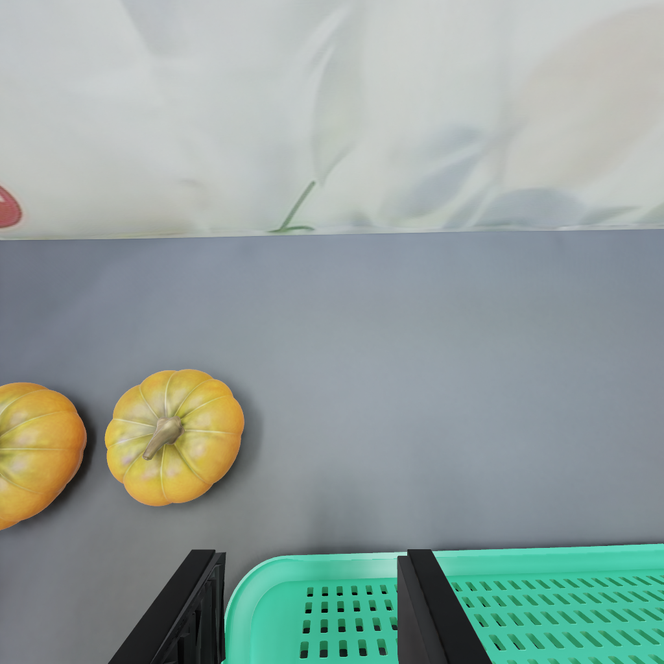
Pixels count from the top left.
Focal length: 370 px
### the depth at the orange pumpkin at [160, 456]?
~0.202 m.

### Camera-wise, the spot at [448, 524] or the spot at [133, 474], which is closer?
The spot at [133, 474].

### Tell me how far into the scene the spot at [528, 330] sits, measured from the camera.
~0.286 m.

